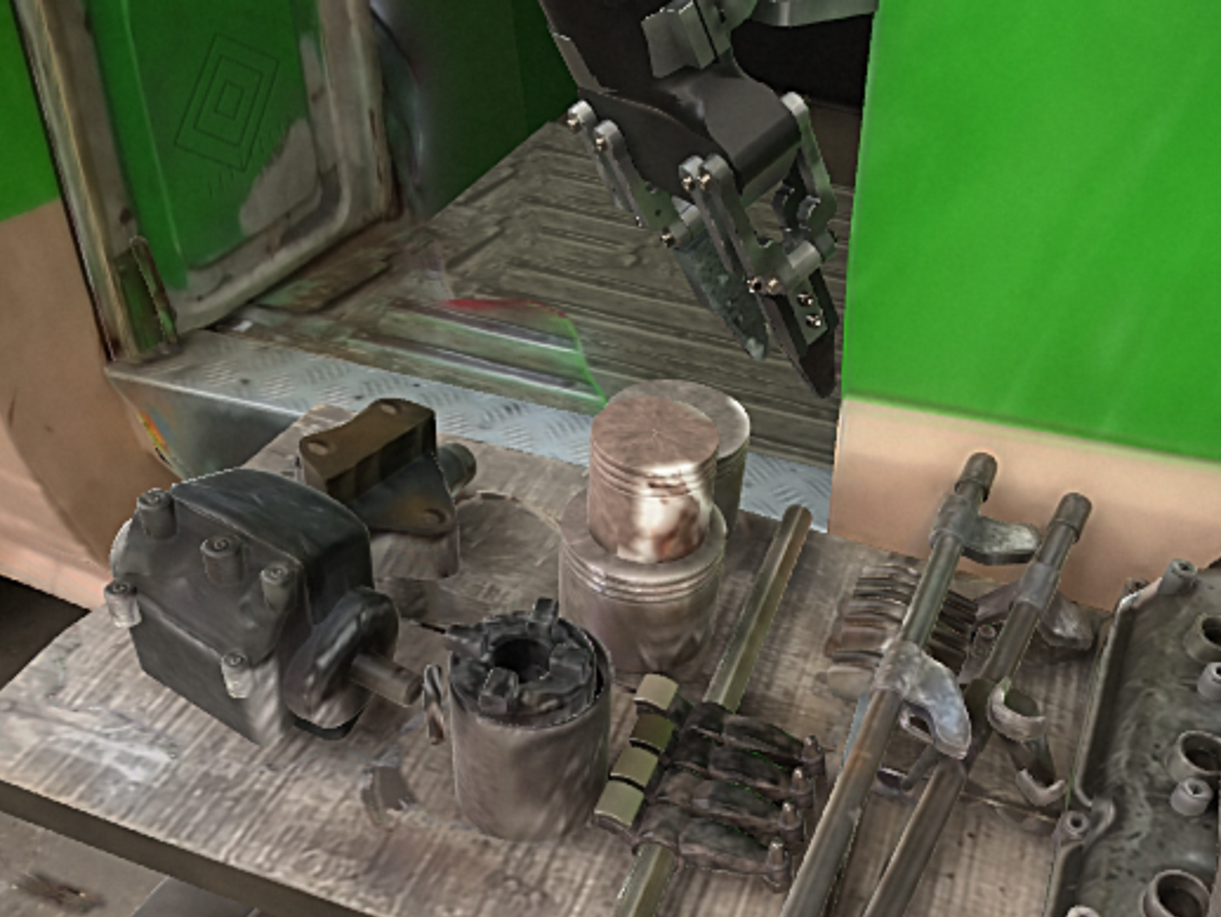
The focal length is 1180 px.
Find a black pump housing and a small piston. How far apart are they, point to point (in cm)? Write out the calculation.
Black pump housing: at (241, 571), depth ≈ 44.0 cm
Small piston: at (635, 479), depth ≈ 49.7 cm
Offset across the image ≈ 14.8 cm
Depth offset = 49.7 - 44.0 = 5.7 cm
Total distance = √(offset across the image² + depth offset²) = √(14.8² + 5.7²) = 15.9 cm
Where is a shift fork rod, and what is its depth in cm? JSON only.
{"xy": [885, 915], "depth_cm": 44.8}
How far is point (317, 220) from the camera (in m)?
1.064
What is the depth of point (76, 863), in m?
1.088
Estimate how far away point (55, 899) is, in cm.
105.8
